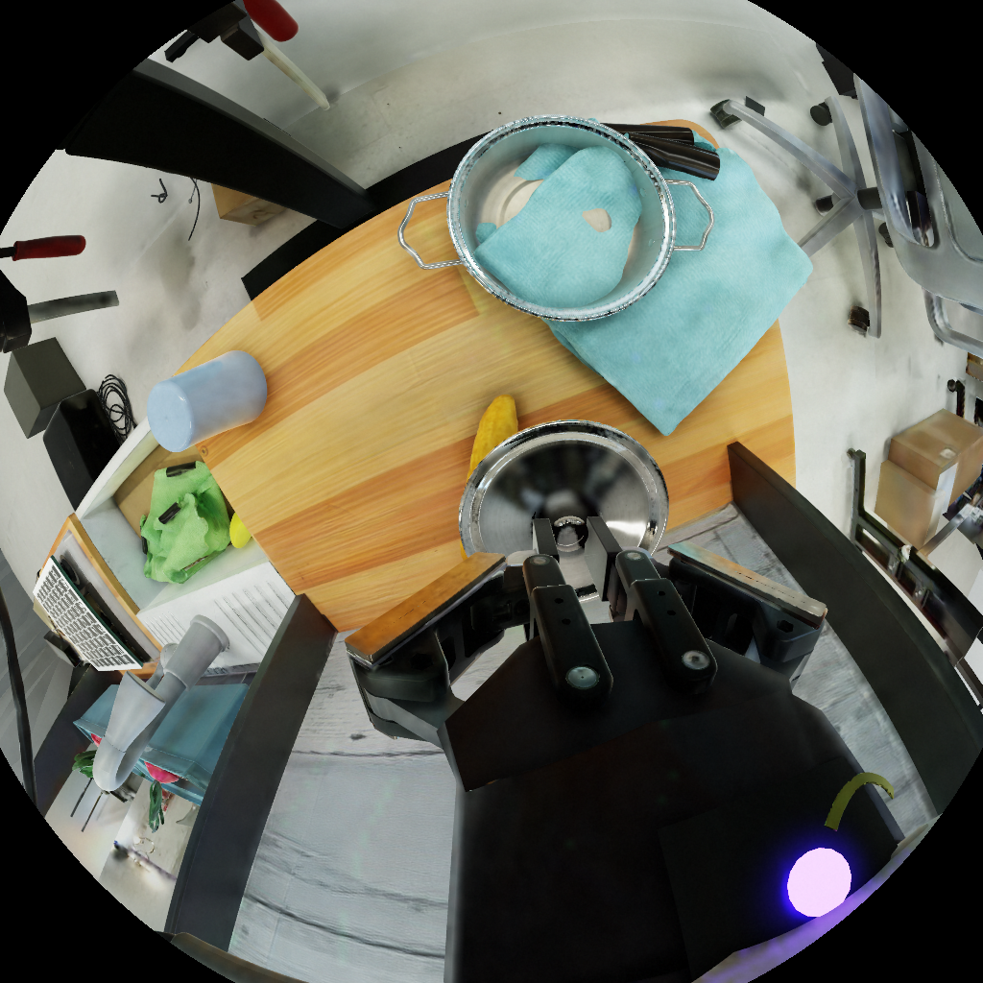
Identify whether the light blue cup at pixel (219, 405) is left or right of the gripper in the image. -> left
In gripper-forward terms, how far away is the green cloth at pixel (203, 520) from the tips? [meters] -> Looks like 0.115 m.
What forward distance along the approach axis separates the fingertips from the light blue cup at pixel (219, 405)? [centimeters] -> Roughly 1.1 cm ahead of the tips.
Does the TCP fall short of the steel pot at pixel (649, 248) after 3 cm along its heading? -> no
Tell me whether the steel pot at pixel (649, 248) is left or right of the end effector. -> Hmm, right.
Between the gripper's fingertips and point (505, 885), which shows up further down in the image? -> Point (505, 885) is further down in the image.
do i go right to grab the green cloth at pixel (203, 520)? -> no
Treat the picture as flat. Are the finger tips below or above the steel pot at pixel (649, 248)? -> The finger tips appear below the steel pot at pixel (649, 248) in the picture.
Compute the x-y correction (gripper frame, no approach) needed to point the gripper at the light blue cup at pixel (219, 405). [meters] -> Go 0.179 m to the left and 0.065 m up.
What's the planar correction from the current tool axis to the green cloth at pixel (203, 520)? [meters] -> To center the green cloth at pixel (203, 520) on the tool axis, the gripper moves 0.319 m to the left and 0.049 m down.
